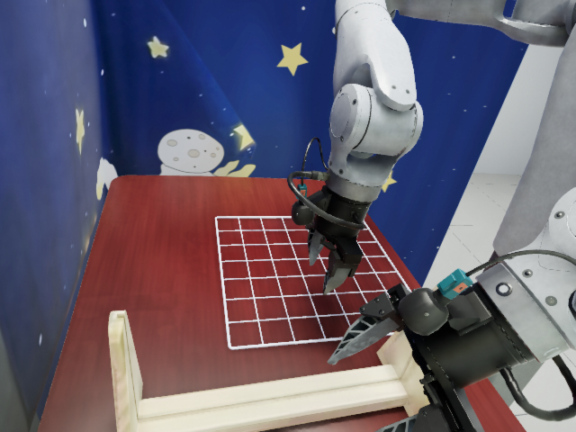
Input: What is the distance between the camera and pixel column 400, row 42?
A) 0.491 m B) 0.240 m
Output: A
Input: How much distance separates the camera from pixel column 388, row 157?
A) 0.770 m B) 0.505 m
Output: B
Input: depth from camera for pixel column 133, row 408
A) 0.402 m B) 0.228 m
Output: A
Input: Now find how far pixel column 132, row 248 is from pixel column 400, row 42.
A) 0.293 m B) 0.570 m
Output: B
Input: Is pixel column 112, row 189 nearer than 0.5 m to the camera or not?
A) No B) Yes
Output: A
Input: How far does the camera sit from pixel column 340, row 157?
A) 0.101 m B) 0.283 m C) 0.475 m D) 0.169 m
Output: C
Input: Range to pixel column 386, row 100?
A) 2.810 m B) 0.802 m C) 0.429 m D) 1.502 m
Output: C
